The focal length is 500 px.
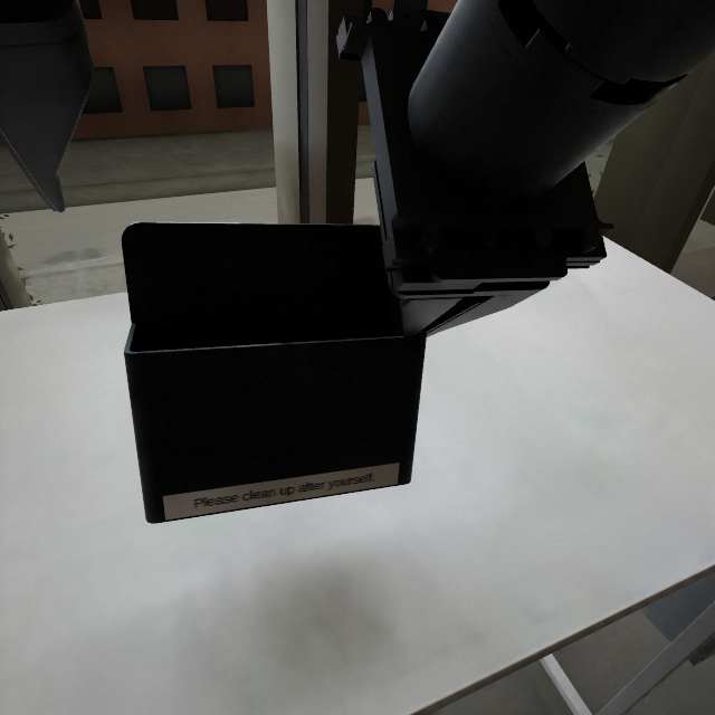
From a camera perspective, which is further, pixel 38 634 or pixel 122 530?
pixel 122 530

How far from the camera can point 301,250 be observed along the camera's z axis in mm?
228

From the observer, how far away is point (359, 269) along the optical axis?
0.24 m

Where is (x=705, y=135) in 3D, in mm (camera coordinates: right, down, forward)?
(1091, -695, 1582)

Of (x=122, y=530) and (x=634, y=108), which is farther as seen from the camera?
(x=122, y=530)

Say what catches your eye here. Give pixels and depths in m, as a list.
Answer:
- black holder (239,354): 0.199 m

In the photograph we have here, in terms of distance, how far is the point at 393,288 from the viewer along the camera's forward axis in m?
0.17

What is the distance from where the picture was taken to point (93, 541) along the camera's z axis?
0.28 m

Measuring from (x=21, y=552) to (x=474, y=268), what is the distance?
0.28 meters

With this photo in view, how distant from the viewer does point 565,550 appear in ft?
0.94

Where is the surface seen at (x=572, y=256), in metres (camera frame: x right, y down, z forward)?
(0.074, -0.035, 0.173)

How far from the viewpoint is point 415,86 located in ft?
0.51

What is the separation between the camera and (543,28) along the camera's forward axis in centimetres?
10.8

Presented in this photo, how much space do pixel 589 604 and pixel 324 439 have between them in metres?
0.17

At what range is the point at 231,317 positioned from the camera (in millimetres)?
230

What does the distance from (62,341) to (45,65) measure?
0.37 meters

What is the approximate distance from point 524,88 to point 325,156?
1.03m

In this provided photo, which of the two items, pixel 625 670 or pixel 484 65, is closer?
pixel 484 65
